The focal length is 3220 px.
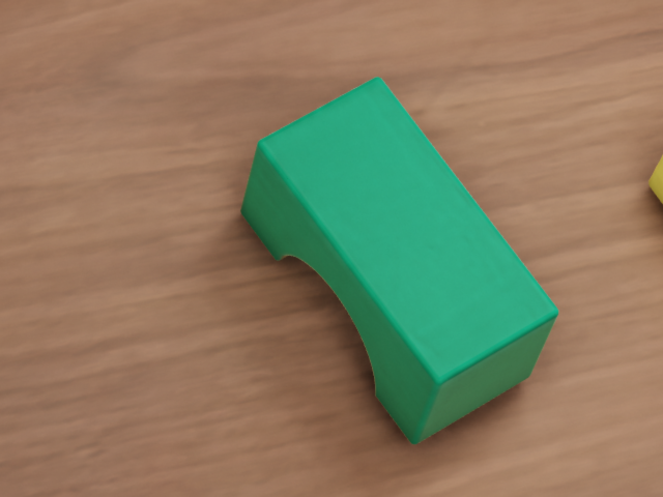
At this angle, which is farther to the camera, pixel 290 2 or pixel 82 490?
pixel 290 2

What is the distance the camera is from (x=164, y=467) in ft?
1.999

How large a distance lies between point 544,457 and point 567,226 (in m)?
0.052

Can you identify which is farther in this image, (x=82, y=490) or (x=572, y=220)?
(x=572, y=220)

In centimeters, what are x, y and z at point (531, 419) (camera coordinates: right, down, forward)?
(3.9, 3.3, 62.8)

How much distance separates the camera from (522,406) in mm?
629

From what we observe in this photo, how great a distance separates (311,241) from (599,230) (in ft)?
0.229

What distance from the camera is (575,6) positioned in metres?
0.674

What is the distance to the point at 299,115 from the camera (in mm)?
650

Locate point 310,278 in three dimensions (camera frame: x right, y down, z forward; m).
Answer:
(-0.004, 0.006, 0.634)

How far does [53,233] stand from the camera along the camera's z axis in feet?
2.059

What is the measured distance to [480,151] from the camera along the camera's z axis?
0.654m

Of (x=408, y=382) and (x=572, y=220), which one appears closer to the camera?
(x=408, y=382)

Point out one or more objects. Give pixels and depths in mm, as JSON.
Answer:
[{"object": "green rectangular arch block", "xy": [341, 209], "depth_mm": 607}]

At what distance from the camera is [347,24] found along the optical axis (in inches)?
26.06

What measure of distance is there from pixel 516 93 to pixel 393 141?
0.180ft

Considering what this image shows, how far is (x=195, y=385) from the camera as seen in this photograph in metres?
0.618
